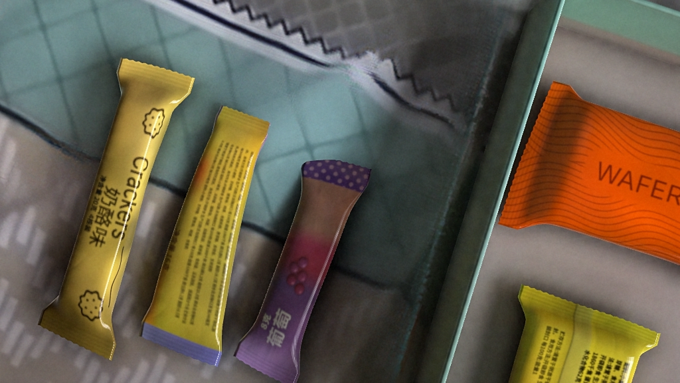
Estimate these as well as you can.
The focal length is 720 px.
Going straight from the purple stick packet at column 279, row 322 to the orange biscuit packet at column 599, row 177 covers 14.9 cm.
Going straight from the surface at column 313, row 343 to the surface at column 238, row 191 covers 7.5 cm.
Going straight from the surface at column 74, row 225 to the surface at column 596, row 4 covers 24.0 cm.
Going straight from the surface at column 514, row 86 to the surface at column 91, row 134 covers 18.8 cm.
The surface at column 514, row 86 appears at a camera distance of 30.4 cm.
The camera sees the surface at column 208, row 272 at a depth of 30.7 cm.
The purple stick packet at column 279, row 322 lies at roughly 30.8 cm from the camera.
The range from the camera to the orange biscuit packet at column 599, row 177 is 30.4 cm.
